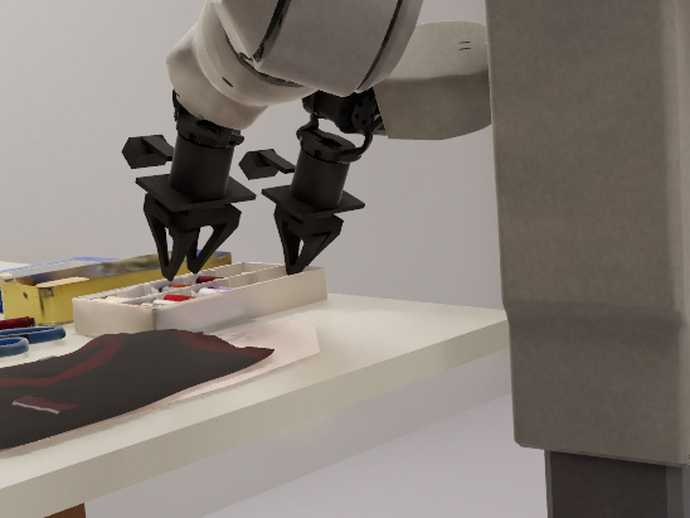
Out of the spot at column 622, row 158 and the spot at column 198, row 260, which is closer in?
The spot at column 622, row 158.
Verify: the spot at column 14, row 282 has smaller depth from the camera than the spot at column 540, row 61.
No.
Does the spot at column 679, row 92 fall at a range of less than 79 inches from the camera?
Yes.
Figure out whether the spot at column 437, row 126 or the spot at column 641, row 46 is nearer the camera.
The spot at column 641, row 46.
Tell me the distance between the spot at column 437, row 126 and the spot at column 14, row 282. (in inches)
20.5 inches.
